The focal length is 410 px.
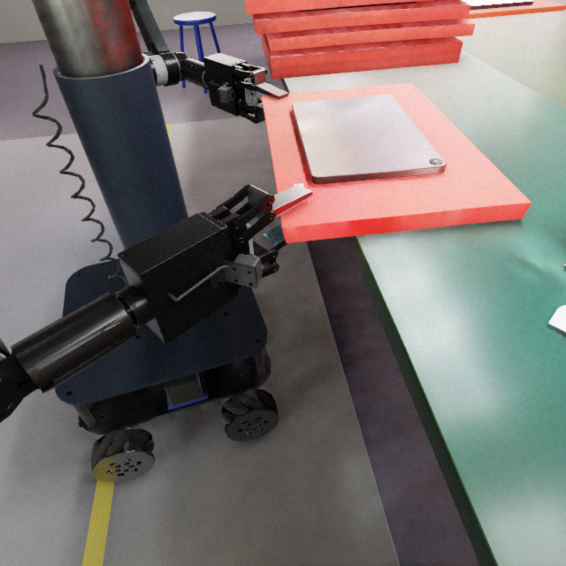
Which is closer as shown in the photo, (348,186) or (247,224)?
(247,224)

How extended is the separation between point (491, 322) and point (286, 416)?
33.15 inches

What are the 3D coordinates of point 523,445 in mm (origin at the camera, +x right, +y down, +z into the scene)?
(163, 110, 276)

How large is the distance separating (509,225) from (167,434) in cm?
96.9

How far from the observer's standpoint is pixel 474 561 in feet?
2.797

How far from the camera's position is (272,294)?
145.2 centimetres

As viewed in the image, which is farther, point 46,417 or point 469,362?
point 46,417

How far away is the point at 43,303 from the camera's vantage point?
4.836 feet

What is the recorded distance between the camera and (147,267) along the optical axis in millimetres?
340

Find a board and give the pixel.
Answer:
(435, 8)

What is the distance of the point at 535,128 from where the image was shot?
62.9cm

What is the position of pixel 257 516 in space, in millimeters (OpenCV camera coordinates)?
(-58, 535, 934)

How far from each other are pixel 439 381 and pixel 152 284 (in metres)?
0.247

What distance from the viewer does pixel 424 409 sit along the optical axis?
1.022ft

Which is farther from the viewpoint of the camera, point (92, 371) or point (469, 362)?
point (92, 371)

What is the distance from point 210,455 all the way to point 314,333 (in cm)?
48.2

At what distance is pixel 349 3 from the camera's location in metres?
0.794

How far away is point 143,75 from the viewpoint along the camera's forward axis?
2.215ft

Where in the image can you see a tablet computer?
(370, 145)
